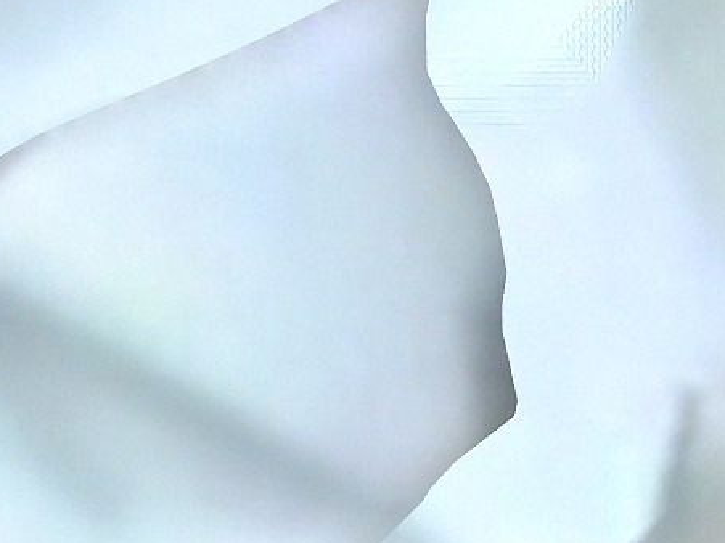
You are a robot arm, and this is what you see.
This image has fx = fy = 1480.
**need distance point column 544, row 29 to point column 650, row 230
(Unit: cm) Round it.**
4

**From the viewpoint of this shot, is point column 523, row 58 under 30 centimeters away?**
yes

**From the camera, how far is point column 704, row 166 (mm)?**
186

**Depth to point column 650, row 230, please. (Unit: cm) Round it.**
19

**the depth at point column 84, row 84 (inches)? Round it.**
7

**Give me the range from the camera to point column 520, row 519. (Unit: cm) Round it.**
21

